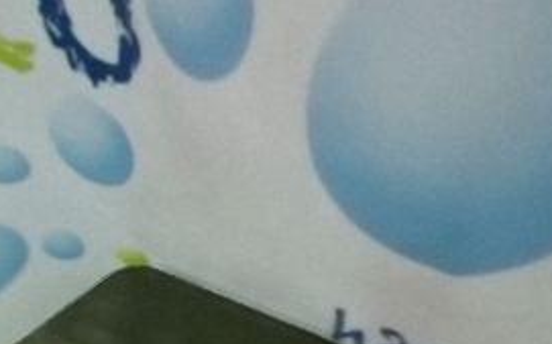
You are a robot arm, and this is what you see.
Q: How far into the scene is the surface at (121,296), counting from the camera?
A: Approx. 299 millimeters
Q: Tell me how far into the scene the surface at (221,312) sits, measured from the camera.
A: Approx. 281 millimeters
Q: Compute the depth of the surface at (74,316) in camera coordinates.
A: Approx. 280 millimeters
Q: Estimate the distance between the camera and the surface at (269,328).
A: Approx. 266 millimeters
